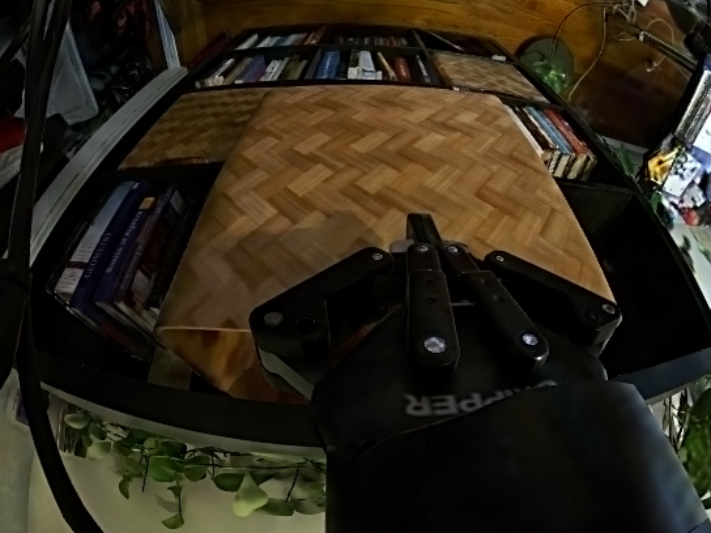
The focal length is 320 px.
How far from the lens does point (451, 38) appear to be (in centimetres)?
110.3

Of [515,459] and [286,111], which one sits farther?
[286,111]

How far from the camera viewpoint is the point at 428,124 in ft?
0.953

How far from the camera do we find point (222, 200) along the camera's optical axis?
0.230 meters

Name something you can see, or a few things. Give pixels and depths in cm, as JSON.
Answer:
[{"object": "blue book", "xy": [114, 237], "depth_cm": 40.2}, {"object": "green trailing plant", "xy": [160, 465], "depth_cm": 42.8}]

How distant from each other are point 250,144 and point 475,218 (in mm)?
208

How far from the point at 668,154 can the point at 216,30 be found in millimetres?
1895

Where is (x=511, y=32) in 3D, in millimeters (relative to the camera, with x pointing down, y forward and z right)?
(-1048, 1060, 687)

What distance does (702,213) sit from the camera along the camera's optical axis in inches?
36.05

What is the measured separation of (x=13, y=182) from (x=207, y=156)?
792 mm

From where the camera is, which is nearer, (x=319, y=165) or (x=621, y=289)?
(x=319, y=165)

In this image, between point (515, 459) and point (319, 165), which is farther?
point (319, 165)

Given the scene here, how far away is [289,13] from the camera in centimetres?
106.6

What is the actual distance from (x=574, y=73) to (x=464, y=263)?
69.63 inches

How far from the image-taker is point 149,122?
59.7cm

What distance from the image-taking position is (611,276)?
1.777ft

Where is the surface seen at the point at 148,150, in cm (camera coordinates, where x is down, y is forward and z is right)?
(-21.8, 51.5, -40.7)

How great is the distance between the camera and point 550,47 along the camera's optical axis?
1.058 metres
